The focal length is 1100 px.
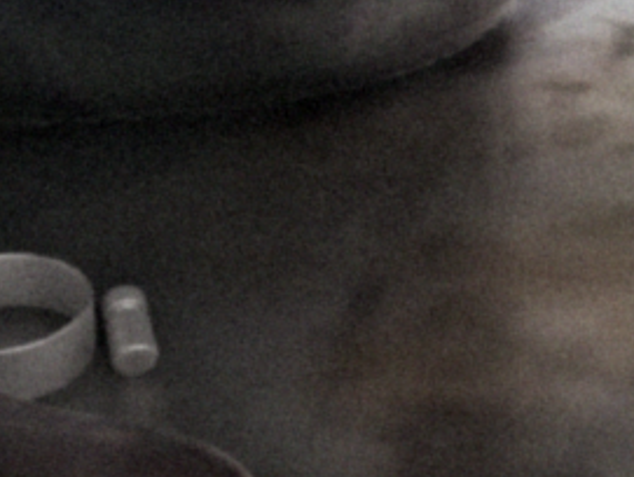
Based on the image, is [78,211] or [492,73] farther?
[492,73]

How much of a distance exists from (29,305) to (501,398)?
0.072m

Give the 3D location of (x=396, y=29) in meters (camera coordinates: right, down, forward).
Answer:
(0.017, -0.046, 0.238)

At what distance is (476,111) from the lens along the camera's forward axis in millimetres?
240

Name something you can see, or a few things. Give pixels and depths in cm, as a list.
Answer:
- grey ring (66,284): 16.4 cm

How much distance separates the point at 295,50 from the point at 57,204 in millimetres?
61

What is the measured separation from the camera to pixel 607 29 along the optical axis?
29.1 centimetres

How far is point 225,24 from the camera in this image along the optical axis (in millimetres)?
214

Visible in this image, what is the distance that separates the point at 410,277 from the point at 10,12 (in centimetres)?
8.8

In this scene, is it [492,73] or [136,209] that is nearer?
[136,209]

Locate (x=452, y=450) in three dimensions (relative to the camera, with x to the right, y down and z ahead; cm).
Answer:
(1.8, 2.8, 14.7)

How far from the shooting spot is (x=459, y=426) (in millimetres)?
151

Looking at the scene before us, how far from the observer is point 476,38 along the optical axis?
275mm

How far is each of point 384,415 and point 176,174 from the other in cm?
7.5

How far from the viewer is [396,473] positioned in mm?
143

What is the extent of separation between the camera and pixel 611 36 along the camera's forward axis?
286 mm

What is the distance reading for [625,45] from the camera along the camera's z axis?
281 millimetres

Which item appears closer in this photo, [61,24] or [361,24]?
[61,24]
